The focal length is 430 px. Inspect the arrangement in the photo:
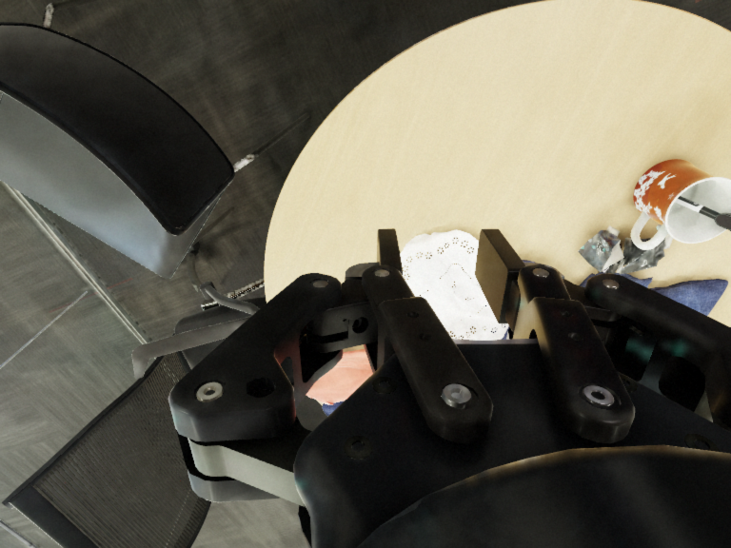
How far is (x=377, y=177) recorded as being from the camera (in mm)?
646

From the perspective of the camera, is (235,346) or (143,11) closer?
(235,346)

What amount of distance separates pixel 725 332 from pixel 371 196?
1.907ft

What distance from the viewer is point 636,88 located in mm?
568

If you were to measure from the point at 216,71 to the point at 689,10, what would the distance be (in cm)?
129.2

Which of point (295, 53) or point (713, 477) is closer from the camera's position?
point (713, 477)

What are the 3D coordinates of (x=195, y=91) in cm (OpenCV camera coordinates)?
(-50.6, -54.2, 126.8)

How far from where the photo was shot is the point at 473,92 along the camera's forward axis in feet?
1.904

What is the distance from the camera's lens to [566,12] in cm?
52.9

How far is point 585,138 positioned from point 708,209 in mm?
183

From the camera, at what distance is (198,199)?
0.745m

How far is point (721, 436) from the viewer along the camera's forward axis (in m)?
0.078

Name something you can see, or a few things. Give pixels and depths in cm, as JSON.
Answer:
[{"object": "plain chair", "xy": [123, 140], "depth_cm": 63.7}]

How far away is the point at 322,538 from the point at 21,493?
996 mm

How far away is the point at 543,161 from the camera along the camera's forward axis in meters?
0.622

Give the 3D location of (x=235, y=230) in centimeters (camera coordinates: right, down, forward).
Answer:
(-45.5, -15.2, 149.3)

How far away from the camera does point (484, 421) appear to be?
0.241 ft

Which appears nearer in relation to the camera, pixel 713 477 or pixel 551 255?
pixel 713 477
